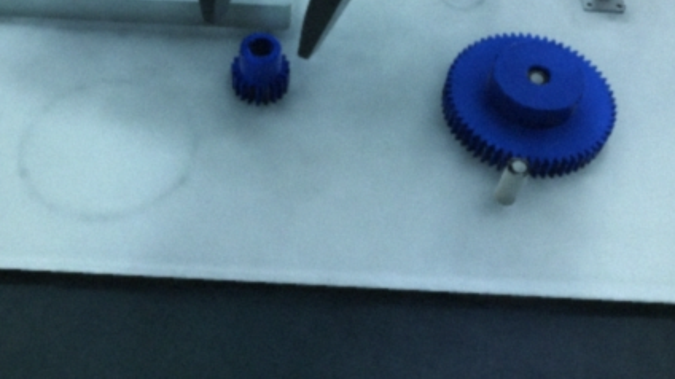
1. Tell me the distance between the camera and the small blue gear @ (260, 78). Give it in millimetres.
I'd say 290 millimeters.
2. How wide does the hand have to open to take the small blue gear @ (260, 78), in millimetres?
About 22 millimeters across.
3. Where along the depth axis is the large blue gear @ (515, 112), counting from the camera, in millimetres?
Somewhere near 278 millimeters.
